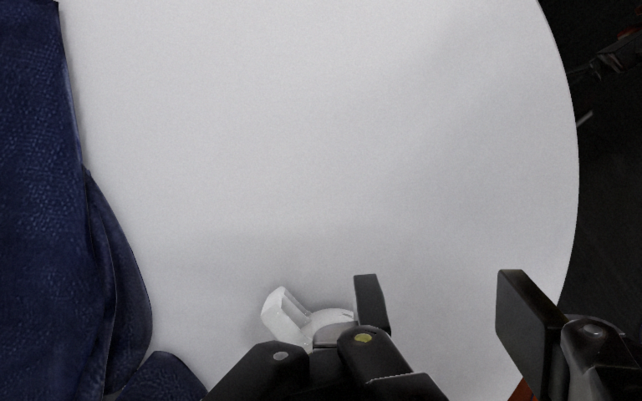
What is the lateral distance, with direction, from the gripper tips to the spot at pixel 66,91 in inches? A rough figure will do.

left by 8 inches

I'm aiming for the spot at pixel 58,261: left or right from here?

left

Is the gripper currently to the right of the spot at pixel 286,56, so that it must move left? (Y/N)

Y

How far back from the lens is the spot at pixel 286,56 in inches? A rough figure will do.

around 16 inches

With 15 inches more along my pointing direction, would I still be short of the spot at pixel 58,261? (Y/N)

N

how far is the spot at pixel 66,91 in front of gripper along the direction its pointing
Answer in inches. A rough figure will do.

around 9 inches

